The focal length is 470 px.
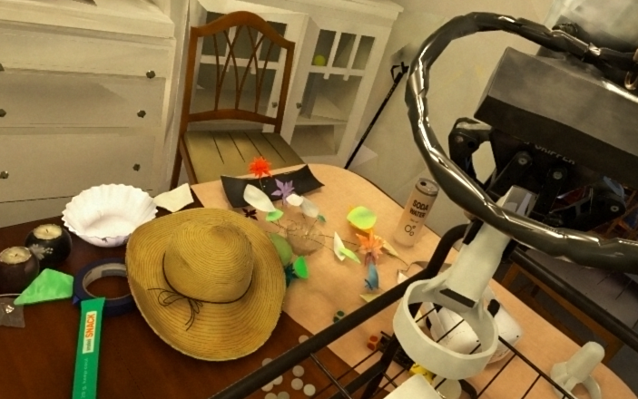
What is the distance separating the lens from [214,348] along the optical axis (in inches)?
29.39

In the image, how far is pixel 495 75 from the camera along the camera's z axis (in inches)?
8.42

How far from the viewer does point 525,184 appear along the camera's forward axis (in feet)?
1.074

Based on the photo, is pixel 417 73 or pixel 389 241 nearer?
pixel 417 73

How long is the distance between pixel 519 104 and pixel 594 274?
197.1 centimetres

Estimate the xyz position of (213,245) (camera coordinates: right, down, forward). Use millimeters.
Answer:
(-165, 72, 776)

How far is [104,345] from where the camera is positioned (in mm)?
745

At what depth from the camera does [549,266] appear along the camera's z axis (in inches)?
71.26

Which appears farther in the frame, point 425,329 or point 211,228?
point 425,329

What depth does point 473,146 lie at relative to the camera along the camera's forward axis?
1.075 feet

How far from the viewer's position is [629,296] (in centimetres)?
176.4

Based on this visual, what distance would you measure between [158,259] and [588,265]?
0.779 meters

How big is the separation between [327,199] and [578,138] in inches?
40.12

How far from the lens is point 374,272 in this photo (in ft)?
3.188

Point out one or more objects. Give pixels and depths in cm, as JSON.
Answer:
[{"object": "paper plant decoration", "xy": [309, 207], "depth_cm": 104.7}, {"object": "white fluted container", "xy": [119, 213], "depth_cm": 97.3}, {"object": "side chair", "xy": [226, 160], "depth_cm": 183.4}, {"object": "tan straw hat", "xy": [220, 293], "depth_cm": 76.0}, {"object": "vr controller", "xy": [460, 281], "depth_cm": 39.3}]

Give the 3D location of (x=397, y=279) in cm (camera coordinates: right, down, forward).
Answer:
(17.4, 17.6, 102.4)

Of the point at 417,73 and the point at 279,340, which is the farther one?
the point at 279,340

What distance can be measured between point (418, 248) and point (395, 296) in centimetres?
66.0
